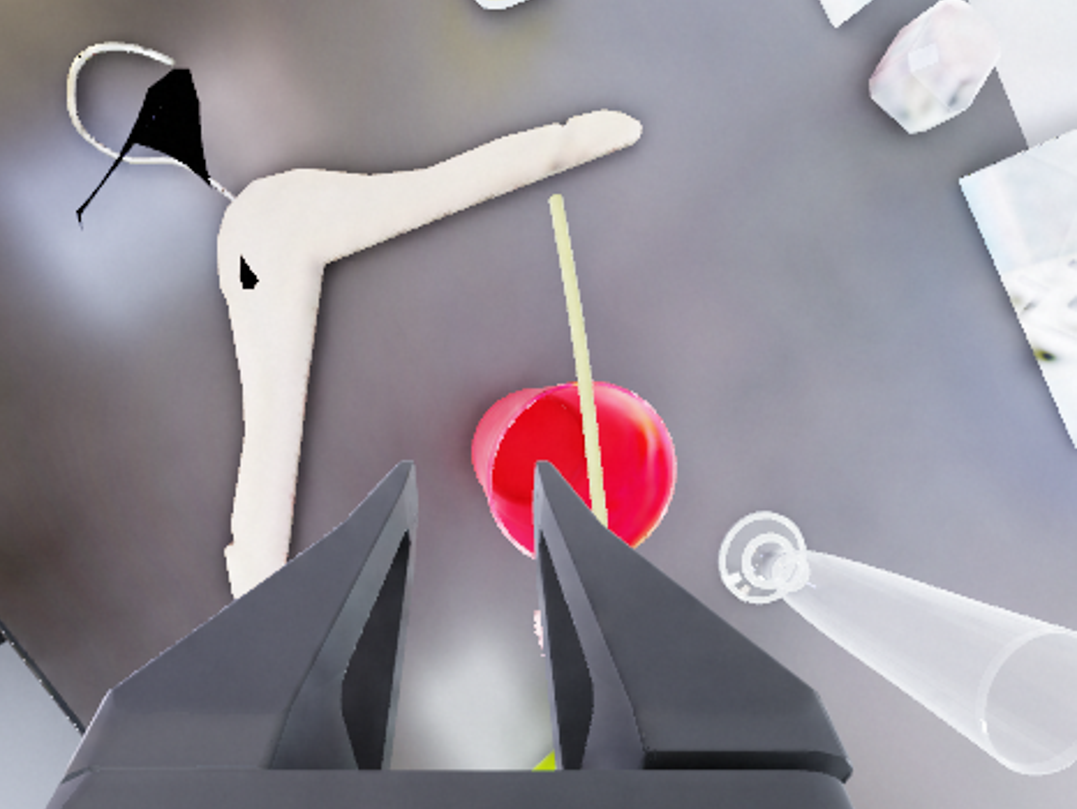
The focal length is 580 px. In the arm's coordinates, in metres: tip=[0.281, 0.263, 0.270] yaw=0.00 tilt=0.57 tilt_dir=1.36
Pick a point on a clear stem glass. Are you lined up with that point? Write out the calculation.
Clear stem glass: pixel (1001, 652)
Going straight down, the gripper lands at: (437, 423)
Offset right in the image ≈ 0.166 m
Offset up in the image ≈ -0.063 m
Image right, in the arm's axes = (cos(yaw), sin(yaw)) = (cos(0.00), sin(0.00)) = (1.000, 0.000)
Image up, in the arm's axes = (-sin(yaw), cos(yaw)) = (0.000, 1.000)
Move = offset right · image right + offset up · image up = 0.166 · (1.000, 0.000) + (-0.063) · (0.000, 1.000) = (0.166, -0.063) m
New position = tip + move = (0.281, 0.263) + (0.166, -0.063) = (0.447, 0.200) m
Length of the move = √(0.166² + (-0.063)²) = 0.178 m
Lined up (within 0.02 m)? 0.178 ≥ 0.02, so no
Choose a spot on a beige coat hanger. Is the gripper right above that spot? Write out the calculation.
Beige coat hanger: pixel (271, 357)
Going straight down, the gripper lands at: (437, 423)
Offset right in the image ≈ -0.080 m
Offset up in the image ≈ 0.033 m
Image right, in the arm's axes = (cos(yaw), sin(yaw)) = (cos(0.00), sin(0.00)) = (1.000, 0.000)
Image up, in the arm's axes = (-sin(yaw), cos(yaw)) = (0.000, 1.000)
Move = offset right · image right + offset up · image up = -0.080 · (1.000, 0.000) + 0.033 · (0.000, 1.000) = (-0.080, 0.033) m
New position = tip + move = (0.281, 0.263) + (-0.080, 0.033) = (0.201, 0.296) m
Length of the move = √((-0.080)² + 0.033²) = 0.087 m
Lined up (within 0.02 m)? 0.087 ≥ 0.02, so no
